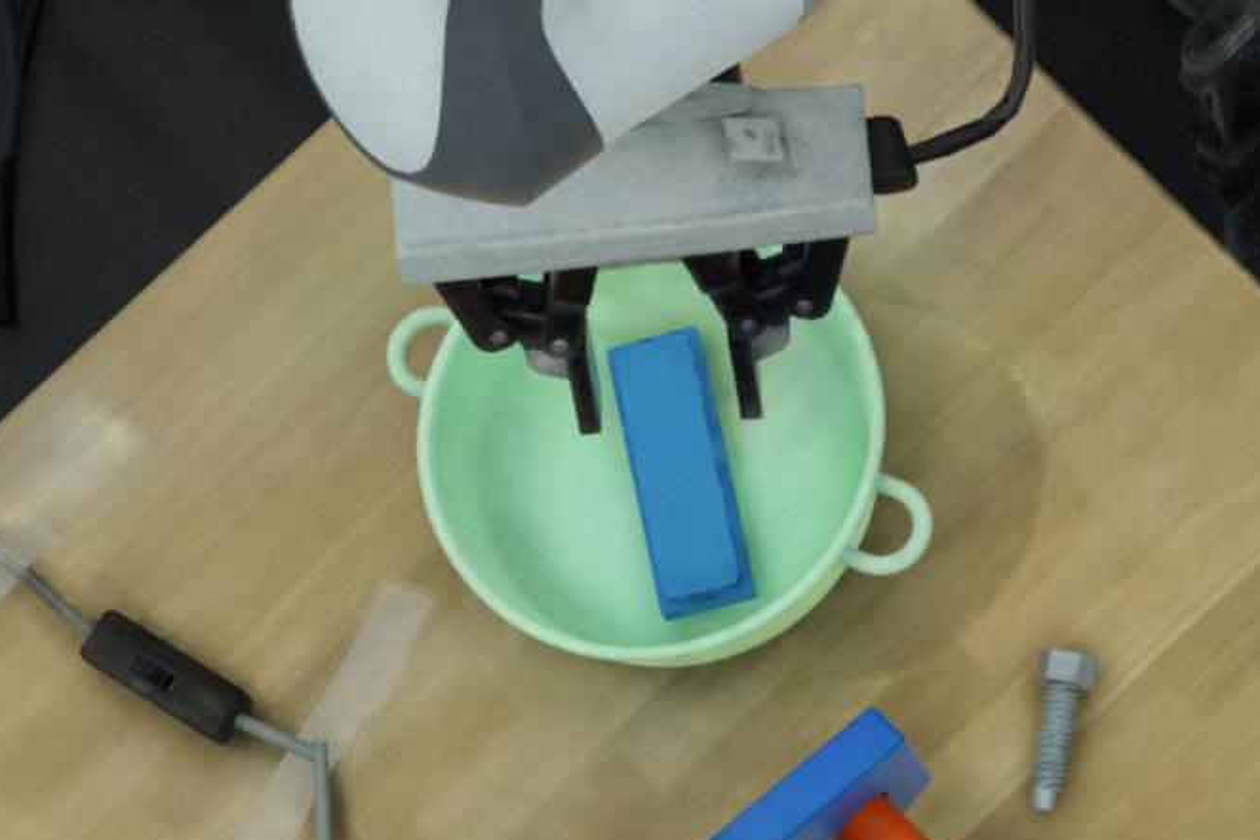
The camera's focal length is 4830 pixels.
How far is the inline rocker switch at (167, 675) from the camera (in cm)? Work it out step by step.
Real size ~ 2.0 cm
Edges: (151, 702), (182, 652)
Size in pixels = sqrt((182 - 151)**2 + (702 - 652)**2) = 59 px
Distance from the camera = focal length * real size / size in pixels = 4830 * 2.0 / 59 = 163.7 cm
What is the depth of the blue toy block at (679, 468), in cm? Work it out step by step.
Real size ~ 9.6 cm
Edges: (651, 337), (710, 609)
Size in pixels = sqrt((710 - 651)**2 + (609 - 337)**2) = 278 px
Distance from the camera = focal length * real size / size in pixels = 4830 * 9.6 / 278 = 166.8 cm
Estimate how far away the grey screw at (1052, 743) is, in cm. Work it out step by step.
Real size ~ 5.2 cm
Edges: (1041, 809), (1070, 651)
Size in pixels = sqrt((1070 - 1041)**2 + (809 - 651)**2) = 161 px
Distance from the camera = focal length * real size / size in pixels = 4830 * 5.2 / 161 = 156.0 cm
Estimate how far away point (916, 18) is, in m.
1.651
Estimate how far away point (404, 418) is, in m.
1.653
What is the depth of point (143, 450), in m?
1.672
